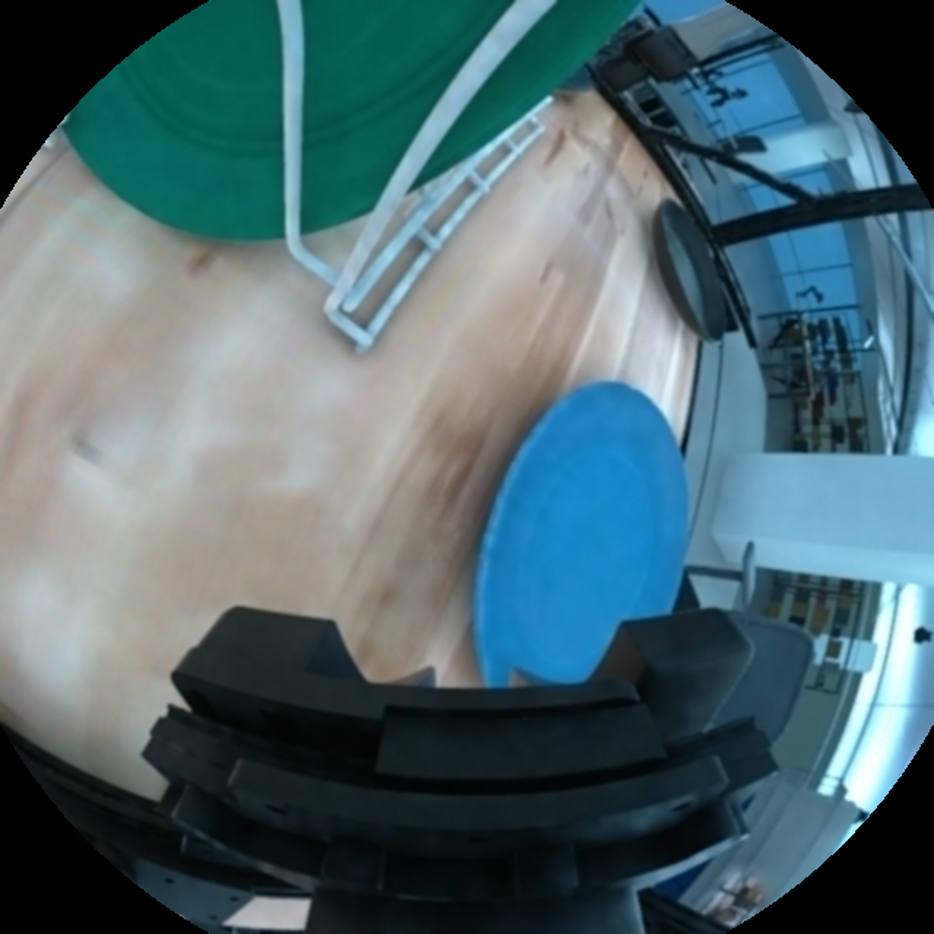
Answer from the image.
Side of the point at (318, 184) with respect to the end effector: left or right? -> Measured against the claw, the point at (318, 184) lies left.
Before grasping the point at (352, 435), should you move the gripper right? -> no
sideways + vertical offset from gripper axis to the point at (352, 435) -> Aligning the claw with the point at (352, 435) in the gripper's own frame takes 5.5 centimeters left and 9.2 centimeters up.
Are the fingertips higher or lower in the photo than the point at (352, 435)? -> The fingertips are lower in the photo.
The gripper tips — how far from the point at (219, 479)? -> The gap from the gripper tips to the point at (219, 479) is around 13.5 centimeters.
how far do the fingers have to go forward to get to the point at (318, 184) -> For the fingertips to be even with the point at (318, 184), the arm must advance 2.1 centimeters.
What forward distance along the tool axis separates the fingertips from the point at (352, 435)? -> For the fingertips to be even with the point at (352, 435), the arm must advance 5.1 centimeters.
